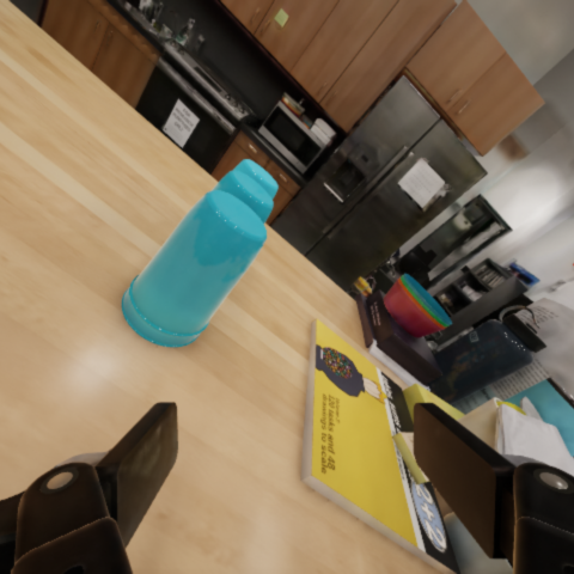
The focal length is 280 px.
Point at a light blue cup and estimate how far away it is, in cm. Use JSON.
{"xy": [185, 278], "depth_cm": 19.4}
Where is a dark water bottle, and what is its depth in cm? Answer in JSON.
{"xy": [471, 370], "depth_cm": 49.8}
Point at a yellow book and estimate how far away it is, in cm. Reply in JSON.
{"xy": [359, 469], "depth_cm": 26.2}
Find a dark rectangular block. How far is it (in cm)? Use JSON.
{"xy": [417, 364], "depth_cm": 49.5}
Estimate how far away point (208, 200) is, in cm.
18.4
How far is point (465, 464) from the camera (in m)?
0.073
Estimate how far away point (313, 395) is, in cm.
29.1
